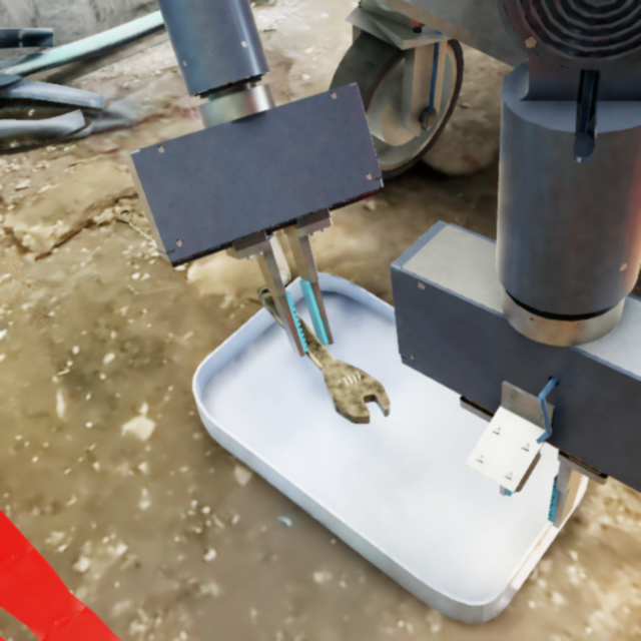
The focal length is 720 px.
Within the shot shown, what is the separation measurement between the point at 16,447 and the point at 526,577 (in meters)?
0.41

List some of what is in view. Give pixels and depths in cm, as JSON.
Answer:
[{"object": "bundled tubes", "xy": [21, 131], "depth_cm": 82.8}, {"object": "adjustable wrench", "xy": [340, 381], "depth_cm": 50.8}]

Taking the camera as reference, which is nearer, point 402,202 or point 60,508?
point 60,508

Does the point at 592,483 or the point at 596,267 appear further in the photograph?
the point at 592,483

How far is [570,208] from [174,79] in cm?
77.6

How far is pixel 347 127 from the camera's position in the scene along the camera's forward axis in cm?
49.4

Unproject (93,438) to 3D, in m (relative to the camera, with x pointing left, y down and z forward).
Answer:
(0.186, 0.097, 0.594)

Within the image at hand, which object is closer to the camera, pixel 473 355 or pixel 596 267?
pixel 596 267

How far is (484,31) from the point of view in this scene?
487 millimetres

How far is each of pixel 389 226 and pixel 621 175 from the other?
0.50m

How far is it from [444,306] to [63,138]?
0.66 metres

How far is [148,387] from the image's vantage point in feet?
2.05

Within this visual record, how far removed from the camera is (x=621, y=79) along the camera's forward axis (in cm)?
23.3

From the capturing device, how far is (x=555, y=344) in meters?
0.30

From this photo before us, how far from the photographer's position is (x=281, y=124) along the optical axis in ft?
1.57

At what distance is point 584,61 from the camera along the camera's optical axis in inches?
9.02

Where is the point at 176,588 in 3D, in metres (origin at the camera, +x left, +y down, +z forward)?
(0.102, 0.190, 0.513)

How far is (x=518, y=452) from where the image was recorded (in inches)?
13.70
